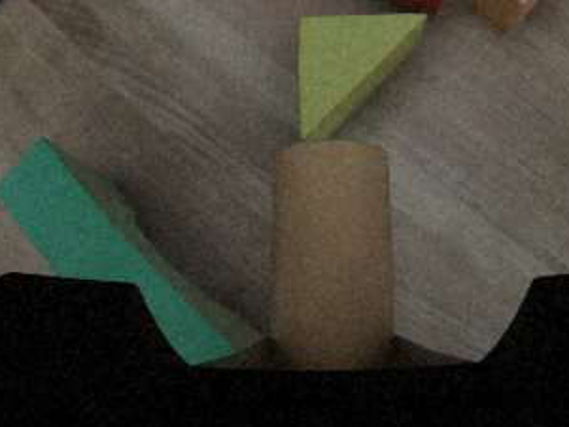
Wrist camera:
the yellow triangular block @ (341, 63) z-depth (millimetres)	255
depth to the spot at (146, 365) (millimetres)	43
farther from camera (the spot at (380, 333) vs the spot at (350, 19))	spot at (350, 19)
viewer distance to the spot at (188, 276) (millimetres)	282
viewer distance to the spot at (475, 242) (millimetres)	270
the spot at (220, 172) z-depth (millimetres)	292
